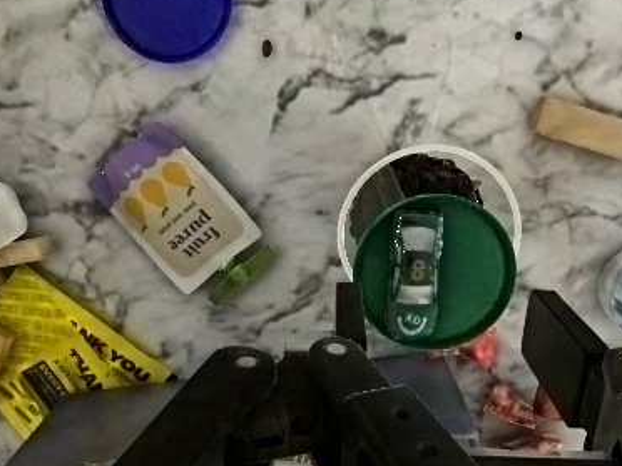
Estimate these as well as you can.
Q1. Check which of the blue lid @ column 158, row 10 and the yellow packet @ column 12, row 391 is farther from the camera.
A: the blue lid
B: the yellow packet
A1. B

Q2. I'd like the real length of the fruit puree pouch @ column 181, row 192, please.
A: 2 in
B: 4 in
A2. B

Q3. Length of the dark green toy car @ column 418, row 314 (longest side)?
A: 3 in
B: 2 in
A3. A

Q4. How far should the jaws open to grab the fruit puree pouch @ column 181, row 192?
A: 3 in
B: 4 in
C: 1 in
D: 2 in
A4. A

Q5. How far should the jaws open to grab the dark green toy car @ column 418, row 314? A rough figure will do.
A5. 1 in

